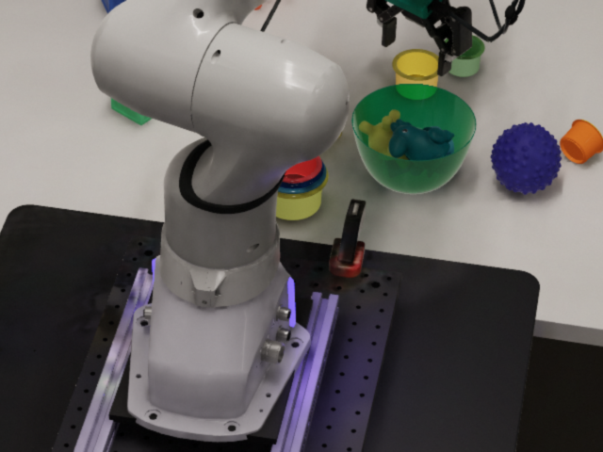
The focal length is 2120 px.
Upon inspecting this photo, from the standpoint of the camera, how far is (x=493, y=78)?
109.16 inches

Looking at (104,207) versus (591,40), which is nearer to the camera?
(104,207)

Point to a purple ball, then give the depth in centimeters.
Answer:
[534,168], 254.7 centimeters

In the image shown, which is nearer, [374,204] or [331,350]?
[331,350]

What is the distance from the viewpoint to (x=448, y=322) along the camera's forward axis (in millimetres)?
2282

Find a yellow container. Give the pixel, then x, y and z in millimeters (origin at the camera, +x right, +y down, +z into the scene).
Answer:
(305, 202), at (5, -28, 2541)

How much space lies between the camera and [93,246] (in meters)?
2.37

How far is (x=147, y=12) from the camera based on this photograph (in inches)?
77.35

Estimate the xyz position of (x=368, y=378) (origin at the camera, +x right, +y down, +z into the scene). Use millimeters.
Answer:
(70, 158, 2202)

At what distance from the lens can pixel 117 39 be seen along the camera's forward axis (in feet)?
6.45

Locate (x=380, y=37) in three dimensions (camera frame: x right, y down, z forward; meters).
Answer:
(0.105, -0.253, 2.837)

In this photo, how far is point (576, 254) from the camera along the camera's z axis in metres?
2.52

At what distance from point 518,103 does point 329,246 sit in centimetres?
47.8

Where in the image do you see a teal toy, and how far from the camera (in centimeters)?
(406, 143), 253.7 centimeters

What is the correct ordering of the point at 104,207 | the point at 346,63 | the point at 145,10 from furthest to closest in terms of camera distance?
the point at 346,63
the point at 104,207
the point at 145,10

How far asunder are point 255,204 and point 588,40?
94.5cm

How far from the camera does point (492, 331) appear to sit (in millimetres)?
2272

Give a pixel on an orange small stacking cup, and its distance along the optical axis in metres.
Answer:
(583,134), 2.620 metres

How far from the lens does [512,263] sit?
2508 millimetres

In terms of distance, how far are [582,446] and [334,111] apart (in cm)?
132.0

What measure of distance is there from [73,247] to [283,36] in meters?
0.59
